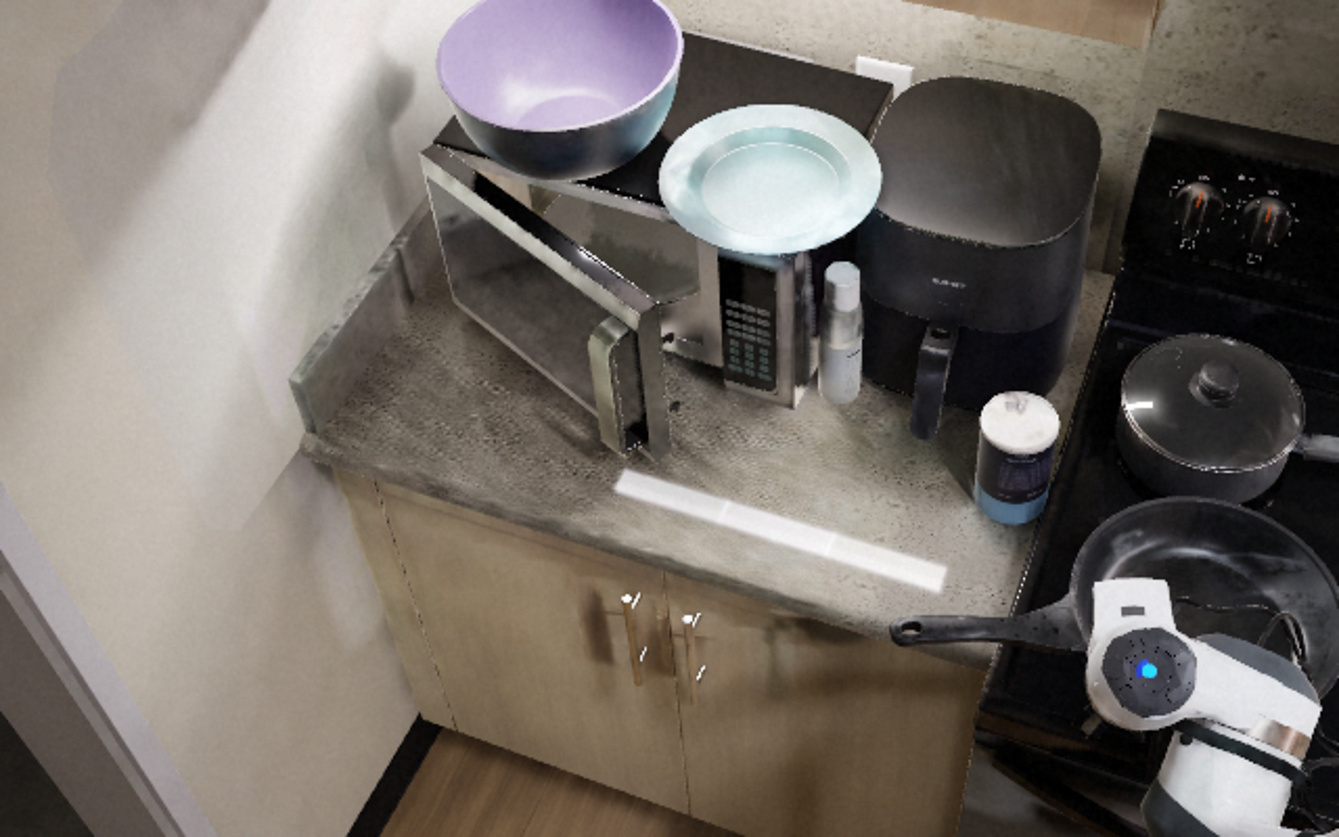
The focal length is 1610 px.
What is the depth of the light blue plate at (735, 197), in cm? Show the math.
True span ≈ 24.8 cm
Opposite edges: (659, 179), (880, 179)
Span in pixels = 880 - 659 = 221 px
Distance from the camera = focal length × true span / span in pixels = 1610 × 24.8 / 221 = 180.7 cm
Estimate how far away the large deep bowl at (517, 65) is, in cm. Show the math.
True span ≈ 27.1 cm
Opposite edges: (443, 91), (675, 91)
Span in pixels = 675 - 443 = 232 px
Distance from the camera = focal length × true span / span in pixels = 1610 × 27.1 / 232 = 188.1 cm
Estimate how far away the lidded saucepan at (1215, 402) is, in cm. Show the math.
True span ≈ 19.1 cm
Opposite edges: (1124, 402), (1303, 402)
Span in pixels = 1303 - 1124 = 179 px
Distance from the camera = focal length × true span / span in pixels = 1610 × 19.1 / 179 = 171.8 cm
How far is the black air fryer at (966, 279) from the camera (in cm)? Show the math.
True span ≈ 39.2 cm
Opposite edges: (947, 410), (996, 79)
Span in pixels = √((996 - 947)² + (410 - 79)²) = 335 px
Distance from the camera = focal length × true span / span in pixels = 1610 × 39.2 / 335 = 188.4 cm
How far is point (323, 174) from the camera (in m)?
1.869
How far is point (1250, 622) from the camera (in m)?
1.662
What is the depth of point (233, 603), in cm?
196.3
